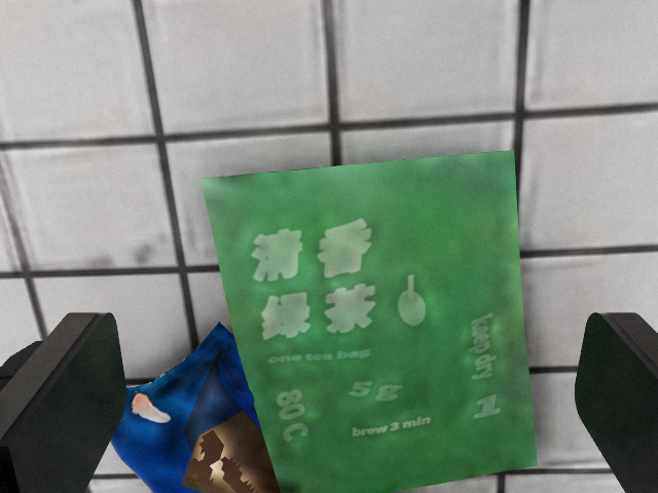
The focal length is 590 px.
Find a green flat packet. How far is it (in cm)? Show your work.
Position in the image: (429, 265)
Edge pixels: (235, 340), (523, 314)
Apparent span = √((523 − 235)² + (340 − 314)²) = 289 px
Physical span ≈ 7.9 cm
Distance = focal length × physical span ÷ apparent span = 590 × 7.9 ÷ 289 = 16.1 cm
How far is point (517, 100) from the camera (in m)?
0.147
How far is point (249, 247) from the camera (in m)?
0.149
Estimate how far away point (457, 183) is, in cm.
15.1
